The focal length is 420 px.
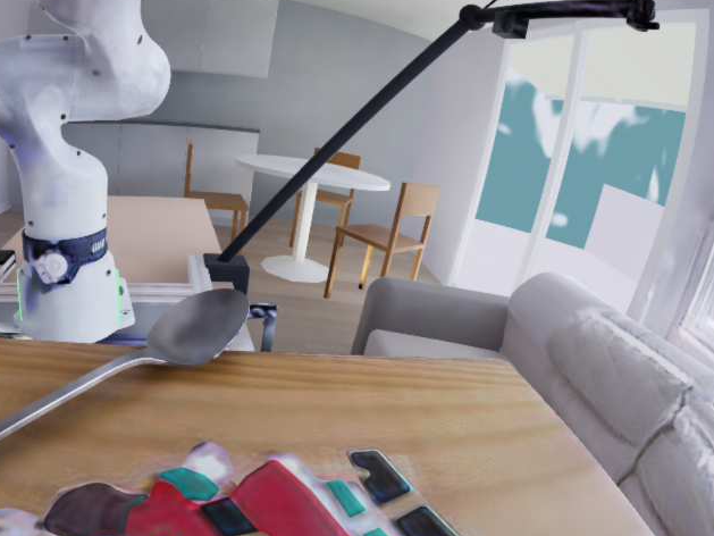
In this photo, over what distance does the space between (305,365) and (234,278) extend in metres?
0.71

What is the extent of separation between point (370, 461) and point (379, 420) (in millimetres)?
22

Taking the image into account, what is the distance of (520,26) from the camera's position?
0.53 m

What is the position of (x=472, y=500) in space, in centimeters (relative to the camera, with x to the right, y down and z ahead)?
(4.0, 7.1, 11.4)

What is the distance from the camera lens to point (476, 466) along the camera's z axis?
0.427ft

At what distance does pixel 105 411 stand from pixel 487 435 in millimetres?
139

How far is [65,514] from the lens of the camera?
70 mm

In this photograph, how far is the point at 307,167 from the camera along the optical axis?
2.435ft

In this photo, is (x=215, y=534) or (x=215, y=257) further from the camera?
(x=215, y=257)

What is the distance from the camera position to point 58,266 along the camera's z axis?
40.0 cm

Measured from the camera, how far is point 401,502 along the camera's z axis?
0.11 metres

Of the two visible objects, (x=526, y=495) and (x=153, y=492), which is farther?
(x=526, y=495)

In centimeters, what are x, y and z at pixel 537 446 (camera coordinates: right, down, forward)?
(7.6, 6.8, 14.8)

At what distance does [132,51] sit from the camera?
1.178ft

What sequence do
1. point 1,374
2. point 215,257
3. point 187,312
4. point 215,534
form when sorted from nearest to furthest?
point 215,534 → point 1,374 → point 187,312 → point 215,257

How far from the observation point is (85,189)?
15.79 inches

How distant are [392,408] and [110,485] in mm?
102
